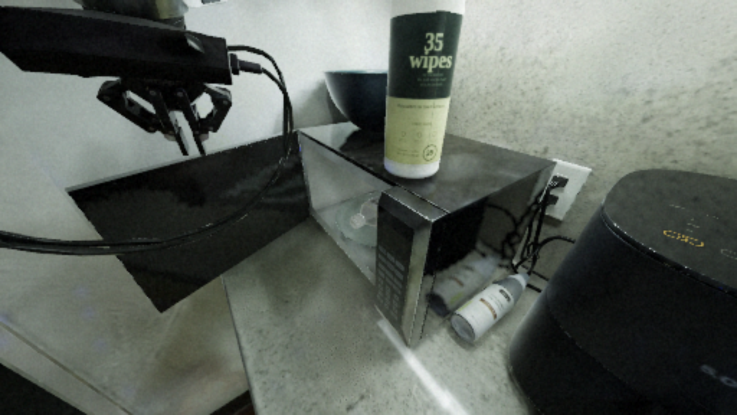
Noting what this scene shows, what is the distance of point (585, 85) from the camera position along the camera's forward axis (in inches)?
15.32

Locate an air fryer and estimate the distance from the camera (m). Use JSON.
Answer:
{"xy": [536, 340], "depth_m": 0.313}

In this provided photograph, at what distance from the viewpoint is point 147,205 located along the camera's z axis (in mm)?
369

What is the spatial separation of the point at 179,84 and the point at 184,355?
0.843m

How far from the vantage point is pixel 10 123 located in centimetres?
36.5

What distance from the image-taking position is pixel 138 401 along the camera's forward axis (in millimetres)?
709

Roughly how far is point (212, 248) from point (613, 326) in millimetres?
617

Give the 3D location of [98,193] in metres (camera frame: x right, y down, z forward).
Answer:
(-0.374, -0.019, 0.321)

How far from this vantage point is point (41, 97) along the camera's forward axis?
370 millimetres

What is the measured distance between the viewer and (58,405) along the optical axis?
1011mm

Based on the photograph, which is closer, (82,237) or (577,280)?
(577,280)

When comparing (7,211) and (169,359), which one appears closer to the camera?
(7,211)

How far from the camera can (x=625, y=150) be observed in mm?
375

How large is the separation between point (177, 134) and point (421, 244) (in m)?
0.358

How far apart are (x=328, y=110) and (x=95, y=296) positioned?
71.0 cm

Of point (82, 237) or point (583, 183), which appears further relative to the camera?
point (82, 237)

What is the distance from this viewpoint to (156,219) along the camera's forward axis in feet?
1.261

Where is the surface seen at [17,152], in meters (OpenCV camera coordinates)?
(-0.576, -0.091, 0.380)
